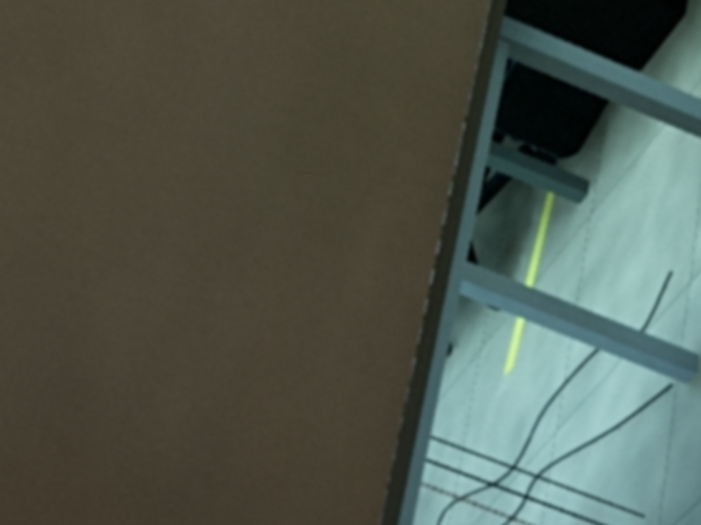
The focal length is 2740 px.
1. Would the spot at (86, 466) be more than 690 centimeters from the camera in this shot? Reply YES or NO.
NO
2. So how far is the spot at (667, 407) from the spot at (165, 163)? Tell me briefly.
Roughly 152 centimeters in a straight line.
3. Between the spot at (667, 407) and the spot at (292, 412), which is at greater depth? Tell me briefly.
The spot at (667, 407) is deeper.
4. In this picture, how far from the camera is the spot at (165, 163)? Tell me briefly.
It's roughly 397 centimeters from the lens.
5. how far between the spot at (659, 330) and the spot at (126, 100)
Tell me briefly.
Around 169 centimeters.
